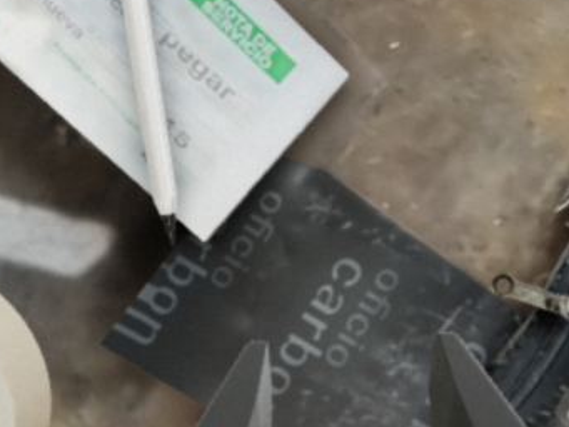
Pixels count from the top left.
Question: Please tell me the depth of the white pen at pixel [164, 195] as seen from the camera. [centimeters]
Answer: 29 cm

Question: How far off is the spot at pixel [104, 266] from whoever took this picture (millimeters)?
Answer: 313 mm

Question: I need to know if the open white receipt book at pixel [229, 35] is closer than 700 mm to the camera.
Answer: Yes

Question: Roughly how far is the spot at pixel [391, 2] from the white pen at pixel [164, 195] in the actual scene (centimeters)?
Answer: 12 cm

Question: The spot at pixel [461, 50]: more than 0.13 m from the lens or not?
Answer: Yes

